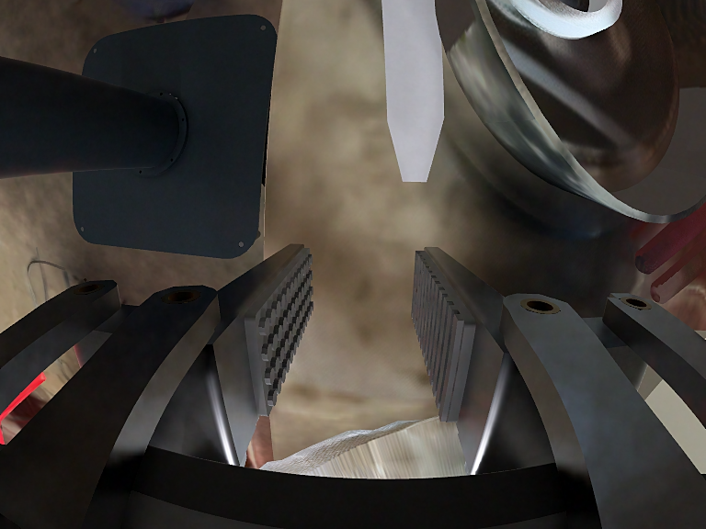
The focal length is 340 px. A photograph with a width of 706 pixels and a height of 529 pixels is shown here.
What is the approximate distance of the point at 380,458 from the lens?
0.121 m

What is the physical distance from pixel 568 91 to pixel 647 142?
4.8cm

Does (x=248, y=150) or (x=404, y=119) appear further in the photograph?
(x=248, y=150)

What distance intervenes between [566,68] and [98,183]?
0.881 meters

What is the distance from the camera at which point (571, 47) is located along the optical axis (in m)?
0.085

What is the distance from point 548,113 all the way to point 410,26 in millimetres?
55

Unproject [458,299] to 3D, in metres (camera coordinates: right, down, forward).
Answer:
(0.020, 0.007, 0.061)

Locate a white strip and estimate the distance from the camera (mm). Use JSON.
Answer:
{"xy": [404, 20], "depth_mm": 92}

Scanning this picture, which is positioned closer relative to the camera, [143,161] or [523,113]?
[523,113]

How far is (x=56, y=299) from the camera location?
39mm

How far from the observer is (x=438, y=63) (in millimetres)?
96

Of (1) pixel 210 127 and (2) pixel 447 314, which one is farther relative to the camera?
(1) pixel 210 127

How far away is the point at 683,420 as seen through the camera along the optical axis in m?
0.089

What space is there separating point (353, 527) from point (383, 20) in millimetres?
125

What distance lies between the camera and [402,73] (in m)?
0.098

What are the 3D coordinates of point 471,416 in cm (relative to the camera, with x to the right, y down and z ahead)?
(1.9, 2.5, 4.9)

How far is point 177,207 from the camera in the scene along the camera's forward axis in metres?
0.649

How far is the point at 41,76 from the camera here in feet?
0.763
